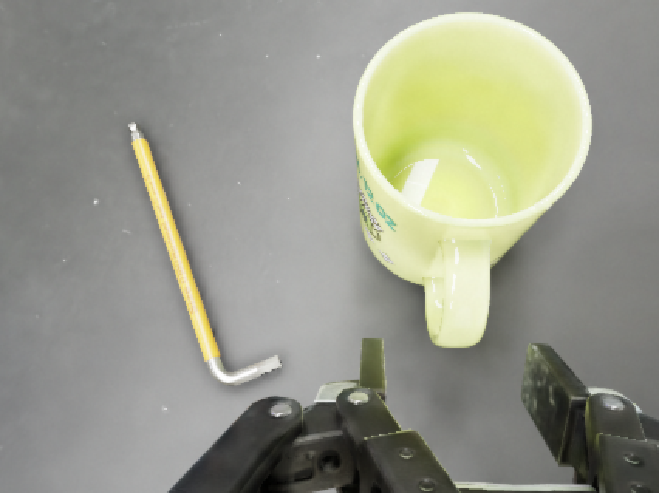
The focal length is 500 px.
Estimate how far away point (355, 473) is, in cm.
12.2
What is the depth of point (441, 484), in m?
0.087
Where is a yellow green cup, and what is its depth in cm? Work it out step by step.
Location: (514, 124)
Opposite edges: (385, 267), (527, 28)
Size in pixels = √((527 − 385)² + (267 − 28)²) = 278 px
Actual size ≈ 11.6 cm
Depth = focal length × actual size / size in pixels = 500 × 11.6 / 278 = 20.9 cm
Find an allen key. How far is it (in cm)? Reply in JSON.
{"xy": [197, 309], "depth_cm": 25.2}
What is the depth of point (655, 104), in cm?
28.6
